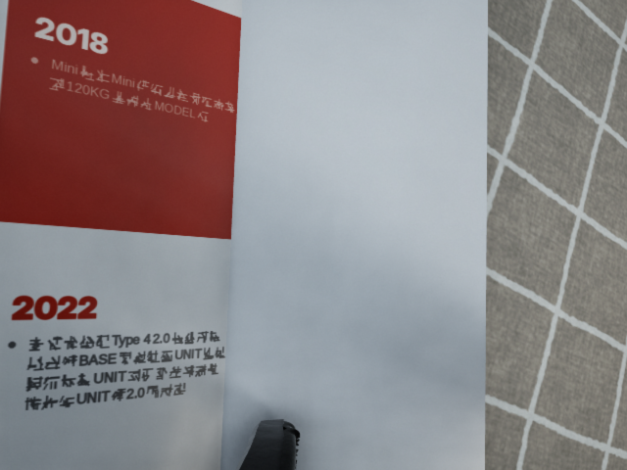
### Vertically, in the tool's frame, how far is it from the tool tip's line to point (582, 150) in centimeters? Format: JSON Use signs: + is up.
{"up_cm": 6.0}

### Which way should I jog the tool to line it up with point (397, 352), left or right? Format: JSON
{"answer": "left"}

### What left-right and up-down translation of the end effector aligns it with point (554, 5), leaving depth alone in centimeters? Format: JSON Positive means left and up.
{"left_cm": -6.5, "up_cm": 11.4}

### Determine if point (582, 150) is positioned left of the end effector. Format: JSON
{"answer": false}

### Tool frame: point (397, 352)'s up/down offset from the tool axis in centimeters? Format: JSON Use signs: + is up.
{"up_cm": 1.8}

